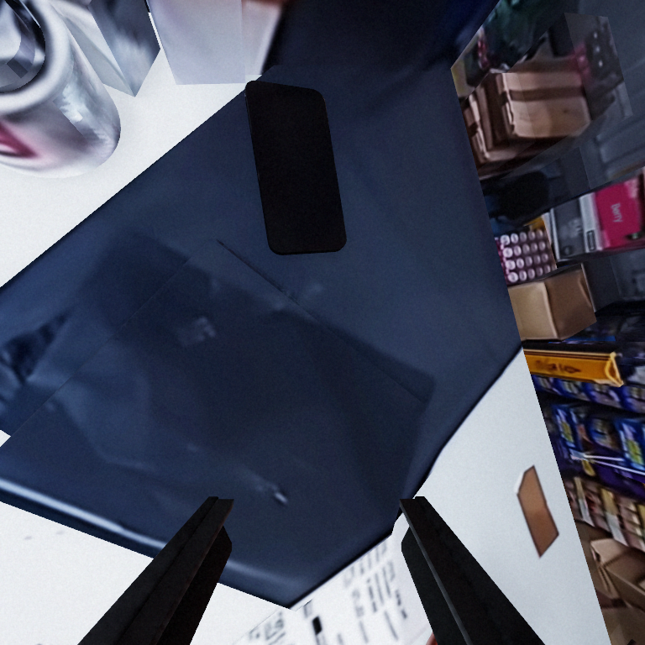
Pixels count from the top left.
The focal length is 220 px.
For this image, determine the depth of the brown carton seen at x=561, y=309. 104.8 cm
For this image, determine the depth of the spot at x=262, y=506. 18.8 cm
For this image, determine the depth of the black phone seen at x=289, y=133. 20.6 cm
For this image, determine the depth of the brown package seen at x=571, y=107. 88.0 cm
For this image, determine the depth of the folded dark blue bag seen at x=98, y=453. 15.9 cm
For this image, determine the depth of the spot at x=281, y=317. 20.0 cm
What depth does the camera see the spot at x=228, y=431 at? 18.3 cm
For the log: distance between the black phone seen at x=289, y=133 and the brown carton seen at x=561, y=309? 144.8 cm
